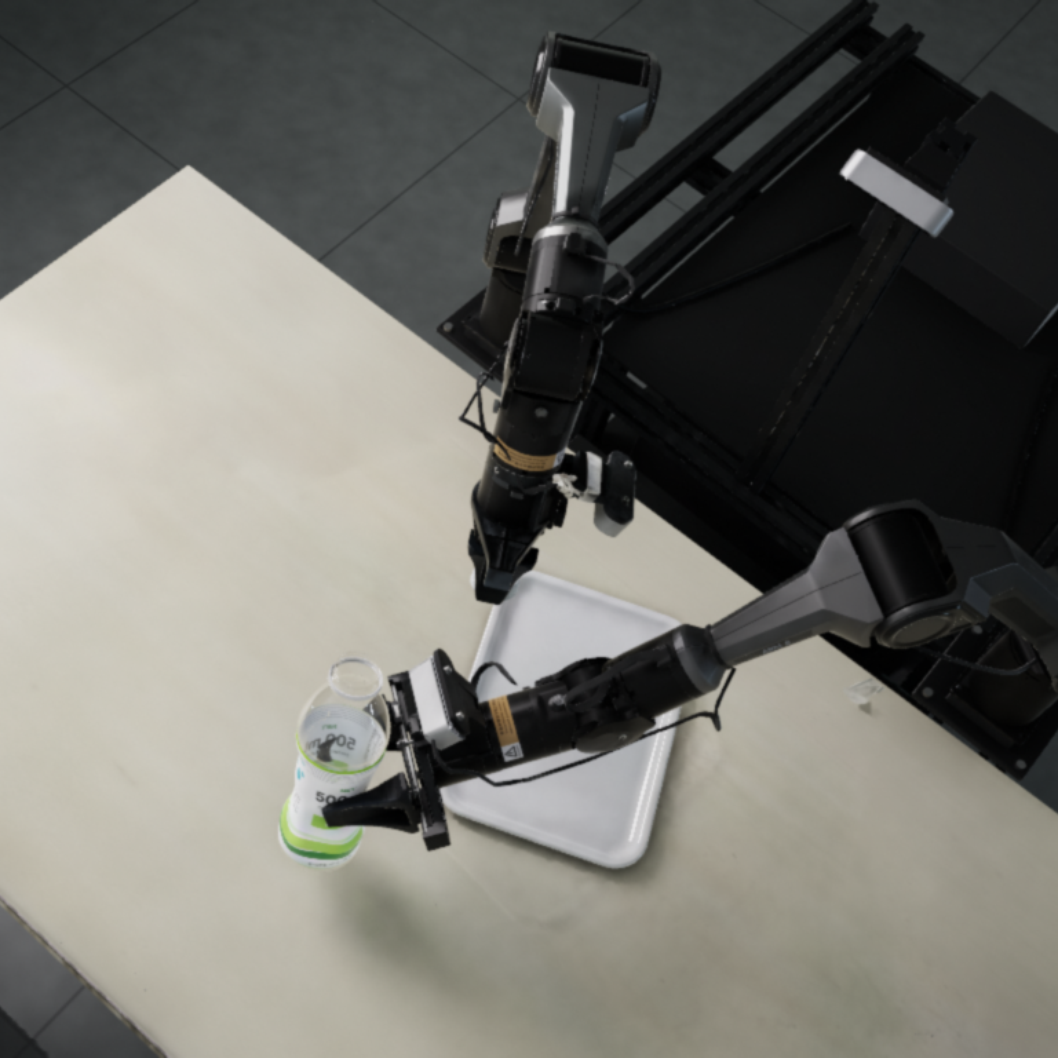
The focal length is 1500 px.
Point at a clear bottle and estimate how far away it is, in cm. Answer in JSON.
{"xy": [357, 723], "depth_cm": 112.3}
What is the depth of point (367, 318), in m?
1.600
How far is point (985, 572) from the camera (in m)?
1.099
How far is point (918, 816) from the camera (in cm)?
138.4
